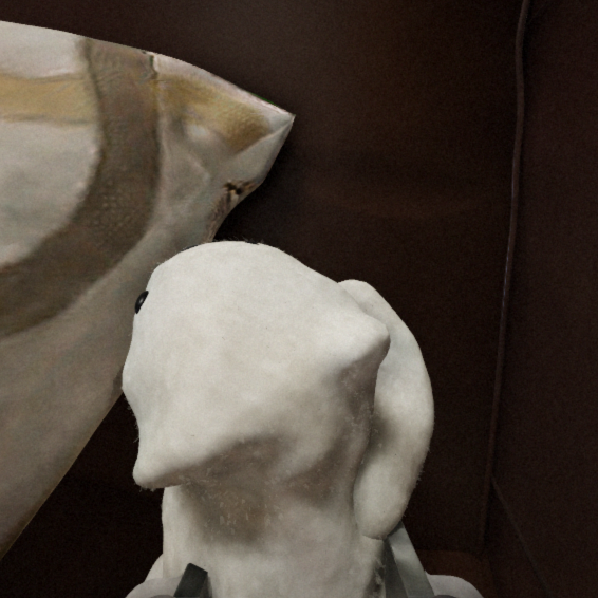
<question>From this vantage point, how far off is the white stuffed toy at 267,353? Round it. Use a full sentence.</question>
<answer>The photo places the white stuffed toy at 267,353 at a depth of 3in.</answer>
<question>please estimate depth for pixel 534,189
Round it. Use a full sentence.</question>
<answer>From the lens, pixel 534,189 is about 7in away.</answer>
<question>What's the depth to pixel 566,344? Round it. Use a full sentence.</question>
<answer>In camera coordinates, pixel 566,344 has a depth of 6in.</answer>
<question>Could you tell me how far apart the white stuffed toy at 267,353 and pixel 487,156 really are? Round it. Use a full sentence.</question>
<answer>Measured in 3D, the distance from the white stuffed toy at 267,353 to pixel 487,156 is 7in.</answer>
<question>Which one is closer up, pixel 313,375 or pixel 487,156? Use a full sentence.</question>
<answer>The nearer to the camera, of pixel 313,375 and pixel 487,156, is pixel 313,375.</answer>
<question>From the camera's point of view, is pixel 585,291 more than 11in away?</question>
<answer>No</answer>
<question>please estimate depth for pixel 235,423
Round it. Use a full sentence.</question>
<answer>Pixel 235,423 sits 3in from the camera.</answer>
